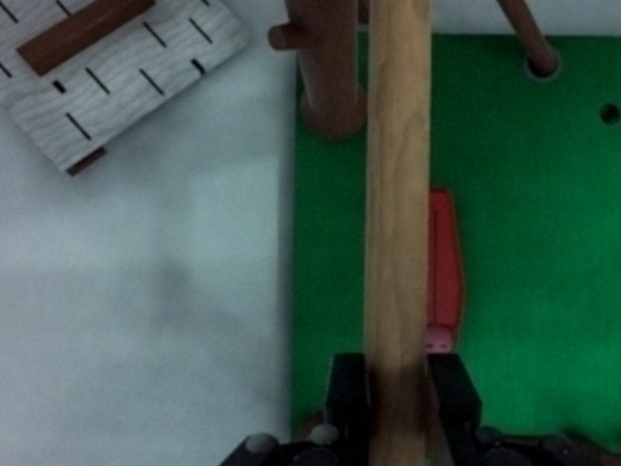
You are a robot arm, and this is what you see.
the square panel seen at (69, 88) depth from viewpoint:
8.5 inches
finger alignment to the square panel seen at (69, 88):
6.0 inches to the left and 2.9 inches up
